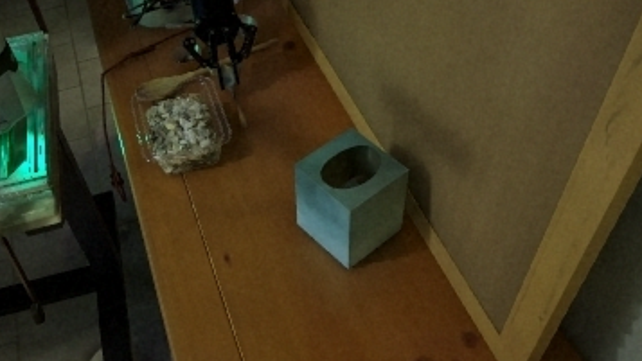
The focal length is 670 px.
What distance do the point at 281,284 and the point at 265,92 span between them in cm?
41.9

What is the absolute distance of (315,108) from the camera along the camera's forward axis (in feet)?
3.91

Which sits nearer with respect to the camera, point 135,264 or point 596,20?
point 596,20

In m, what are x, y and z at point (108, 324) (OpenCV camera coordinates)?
(-0.557, 0.378, 1.731)

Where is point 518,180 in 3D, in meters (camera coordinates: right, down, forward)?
(0.208, 0.000, 0.720)

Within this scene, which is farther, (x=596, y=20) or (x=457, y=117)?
(x=457, y=117)

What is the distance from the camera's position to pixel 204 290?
0.94 metres

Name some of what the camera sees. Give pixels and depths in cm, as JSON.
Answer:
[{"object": "light blue tissue box", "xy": [356, 189], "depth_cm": 89.1}, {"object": "clear plastic container", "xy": [144, 97], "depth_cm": 113.5}]

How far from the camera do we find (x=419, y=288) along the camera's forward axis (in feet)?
3.09

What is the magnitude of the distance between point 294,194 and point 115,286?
948 millimetres

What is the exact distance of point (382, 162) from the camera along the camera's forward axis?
0.92m

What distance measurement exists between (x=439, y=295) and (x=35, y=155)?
0.83 metres

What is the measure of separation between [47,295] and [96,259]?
0.18 meters

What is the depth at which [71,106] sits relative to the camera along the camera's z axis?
2539mm

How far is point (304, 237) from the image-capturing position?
1.00 meters

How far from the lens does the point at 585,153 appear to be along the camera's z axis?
1.984 ft

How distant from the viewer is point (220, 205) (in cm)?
104.7

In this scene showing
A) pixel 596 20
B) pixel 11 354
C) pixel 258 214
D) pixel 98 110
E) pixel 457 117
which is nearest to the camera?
pixel 596 20
